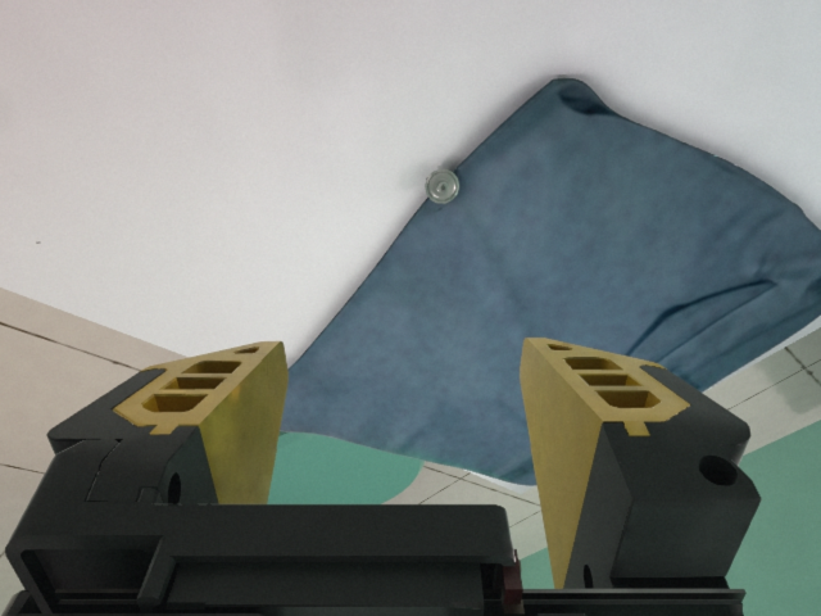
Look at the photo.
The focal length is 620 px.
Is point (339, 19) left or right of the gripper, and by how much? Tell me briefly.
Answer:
Maybe 3.1 cm left.
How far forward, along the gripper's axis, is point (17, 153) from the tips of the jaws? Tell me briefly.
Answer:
Close to 15.5 cm.
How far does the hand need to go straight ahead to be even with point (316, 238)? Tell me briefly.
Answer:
Approximately 19.7 cm.
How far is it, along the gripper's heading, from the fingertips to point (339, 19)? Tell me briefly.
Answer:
About 16.9 cm, forward only.
